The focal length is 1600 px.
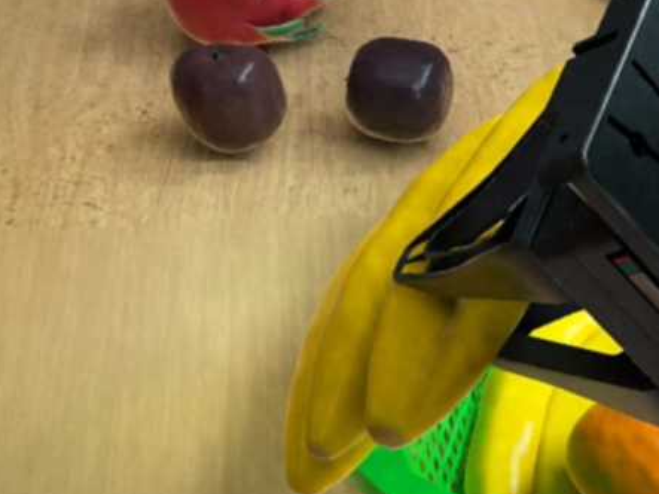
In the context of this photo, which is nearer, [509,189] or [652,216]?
[652,216]

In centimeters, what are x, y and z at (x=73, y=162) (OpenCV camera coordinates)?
(-14.1, -4.6, 88.1)

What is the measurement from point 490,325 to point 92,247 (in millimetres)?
447

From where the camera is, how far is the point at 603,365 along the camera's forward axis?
377mm

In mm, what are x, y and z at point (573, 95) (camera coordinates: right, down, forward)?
(50, -31, 333)

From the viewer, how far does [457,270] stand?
374 mm

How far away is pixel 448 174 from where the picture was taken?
0.456 m

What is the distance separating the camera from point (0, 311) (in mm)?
781

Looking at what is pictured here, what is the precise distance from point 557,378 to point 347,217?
439 mm

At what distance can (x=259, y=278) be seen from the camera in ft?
2.593

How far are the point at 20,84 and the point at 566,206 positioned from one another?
0.660 m

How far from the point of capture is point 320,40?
0.969 m

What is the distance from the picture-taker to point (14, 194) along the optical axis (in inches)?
33.86

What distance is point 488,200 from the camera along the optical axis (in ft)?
1.303

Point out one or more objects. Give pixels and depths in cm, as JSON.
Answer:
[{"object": "dark purple fruit", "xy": [250, 98], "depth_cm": 84.0}]

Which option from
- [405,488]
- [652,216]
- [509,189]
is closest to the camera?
[652,216]

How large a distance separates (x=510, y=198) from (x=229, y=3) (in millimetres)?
551

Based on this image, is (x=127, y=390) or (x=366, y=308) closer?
(x=366, y=308)
